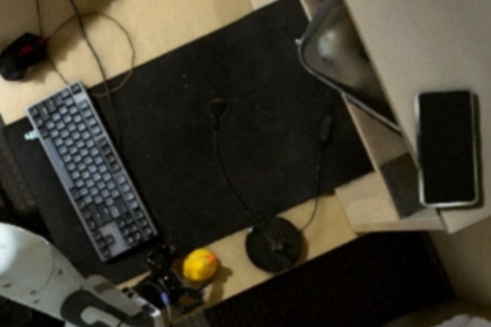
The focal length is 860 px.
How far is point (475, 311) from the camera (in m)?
2.224
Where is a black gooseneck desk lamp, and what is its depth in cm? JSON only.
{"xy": [264, 238], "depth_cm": 180.7}
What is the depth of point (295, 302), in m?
2.602
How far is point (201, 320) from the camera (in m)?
2.604
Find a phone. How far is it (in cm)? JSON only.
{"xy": [451, 116], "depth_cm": 105.3}
